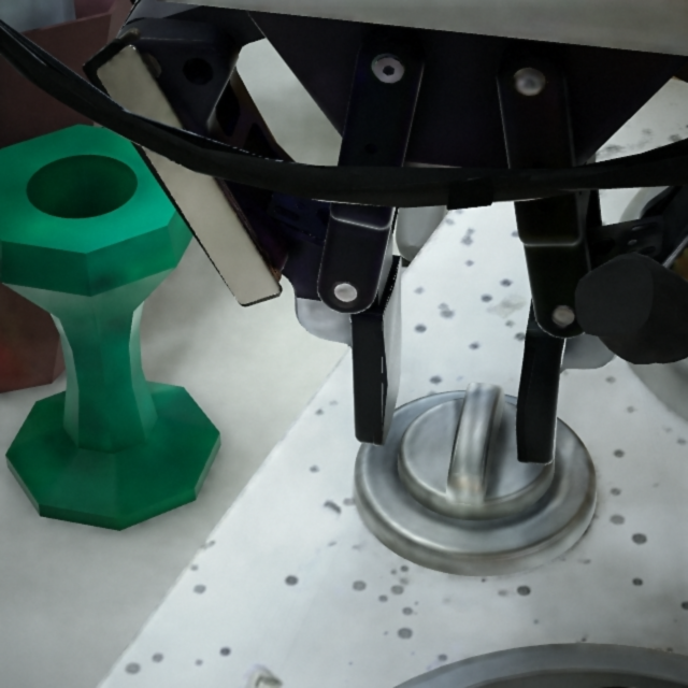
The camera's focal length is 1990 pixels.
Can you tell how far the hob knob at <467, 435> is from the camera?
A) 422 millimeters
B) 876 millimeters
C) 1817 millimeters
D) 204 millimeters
A

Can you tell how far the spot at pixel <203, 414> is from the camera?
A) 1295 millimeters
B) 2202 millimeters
A

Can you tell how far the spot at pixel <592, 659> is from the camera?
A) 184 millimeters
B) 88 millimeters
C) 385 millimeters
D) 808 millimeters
C

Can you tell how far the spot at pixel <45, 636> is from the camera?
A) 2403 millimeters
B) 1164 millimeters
B

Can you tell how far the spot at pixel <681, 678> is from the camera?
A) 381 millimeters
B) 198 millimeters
A

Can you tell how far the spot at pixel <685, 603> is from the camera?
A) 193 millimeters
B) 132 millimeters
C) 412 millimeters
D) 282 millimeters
C

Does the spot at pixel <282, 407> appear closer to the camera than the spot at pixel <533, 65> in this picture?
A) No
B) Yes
A

